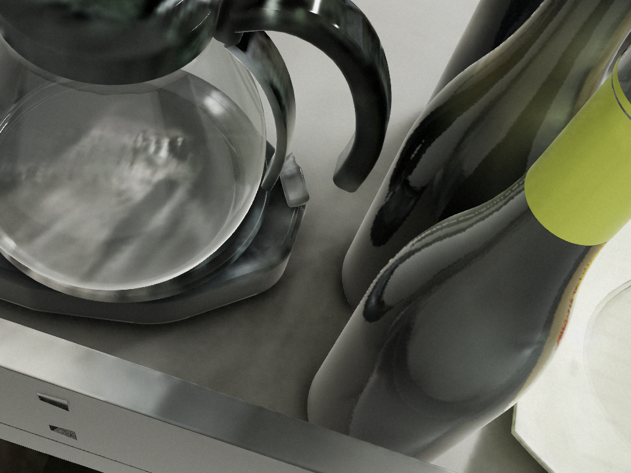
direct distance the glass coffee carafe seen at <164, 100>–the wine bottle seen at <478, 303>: 14.5cm
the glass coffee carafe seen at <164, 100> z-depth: 30.2cm
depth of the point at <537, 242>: 23.1cm
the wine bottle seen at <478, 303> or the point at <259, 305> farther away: The point at <259, 305>
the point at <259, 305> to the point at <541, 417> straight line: 17.1cm
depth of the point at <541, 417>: 42.6cm
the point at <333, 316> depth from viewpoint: 45.4cm
